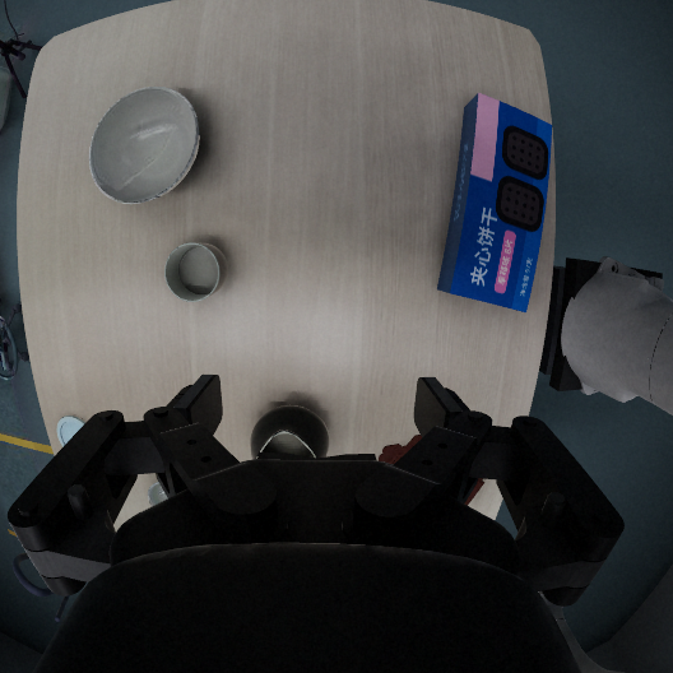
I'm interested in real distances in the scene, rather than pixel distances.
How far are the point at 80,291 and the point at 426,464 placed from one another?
1.432 feet

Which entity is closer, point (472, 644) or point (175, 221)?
point (472, 644)

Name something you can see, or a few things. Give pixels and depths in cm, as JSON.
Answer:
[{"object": "white bowl", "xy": [131, 143], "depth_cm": 30.3}, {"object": "black stand", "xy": [22, 57], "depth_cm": 68.9}, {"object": "cup", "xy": [189, 263], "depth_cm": 34.8}, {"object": "blue cookie box", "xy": [477, 267], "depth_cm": 32.9}]

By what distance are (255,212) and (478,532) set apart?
0.349 metres

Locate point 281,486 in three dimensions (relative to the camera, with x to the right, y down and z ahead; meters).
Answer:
(-0.012, 0.034, 0.074)

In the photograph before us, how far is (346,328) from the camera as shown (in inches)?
15.05

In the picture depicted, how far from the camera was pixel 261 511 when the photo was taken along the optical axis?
55 mm

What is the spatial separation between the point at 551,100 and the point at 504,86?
4.182 feet

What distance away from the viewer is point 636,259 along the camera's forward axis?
50.71 inches

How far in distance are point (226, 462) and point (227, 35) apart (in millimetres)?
440

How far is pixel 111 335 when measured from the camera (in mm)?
366

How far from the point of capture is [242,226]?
0.347 m

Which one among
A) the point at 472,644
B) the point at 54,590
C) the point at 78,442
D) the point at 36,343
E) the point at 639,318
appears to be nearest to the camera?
the point at 472,644

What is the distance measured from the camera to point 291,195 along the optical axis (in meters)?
0.343

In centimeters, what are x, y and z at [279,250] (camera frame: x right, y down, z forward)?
(-5.8, -9.0, 35.7)

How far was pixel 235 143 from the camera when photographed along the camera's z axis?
1.062 feet

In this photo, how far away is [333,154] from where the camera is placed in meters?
0.335

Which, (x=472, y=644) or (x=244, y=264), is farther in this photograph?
(x=244, y=264)
